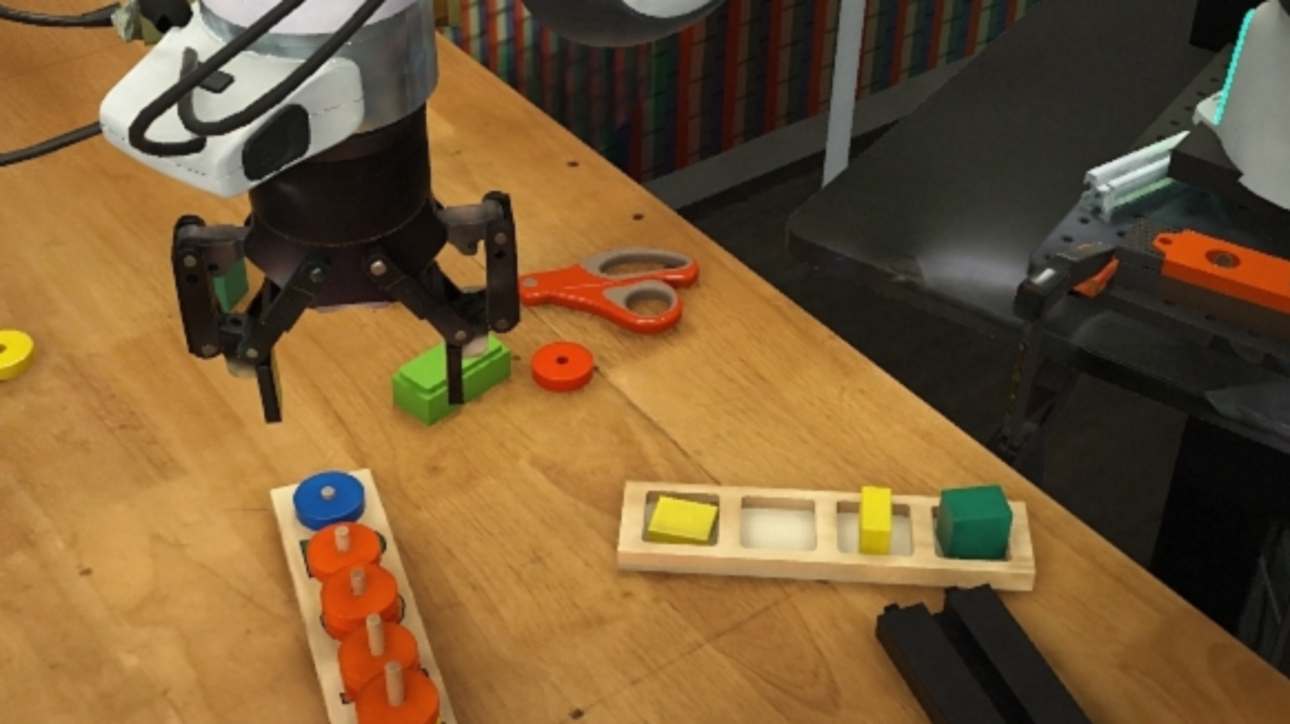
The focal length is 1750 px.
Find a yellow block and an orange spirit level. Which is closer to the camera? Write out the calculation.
Yellow block: pixel (669, 527), depth: about 90.9 cm
Orange spirit level: pixel (1166, 254), depth: about 101.2 cm
Compare the depths: 90.9 < 101.2
Closer to the camera: yellow block
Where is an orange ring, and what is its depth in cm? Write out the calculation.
Position in the image: (396, 720)
Edge pixels: (355, 707), (439, 707)
Apparent size = 439 - 355 = 84 px
Actual size: about 3.7 cm
Distance = focal length * actual size / apparent size = 1750 * 3.7 / 84 = 77.1 cm
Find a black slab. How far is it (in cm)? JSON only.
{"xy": [1026, 722], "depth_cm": 81.7}
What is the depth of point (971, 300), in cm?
103.4
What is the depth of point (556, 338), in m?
1.06
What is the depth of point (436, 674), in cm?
82.6
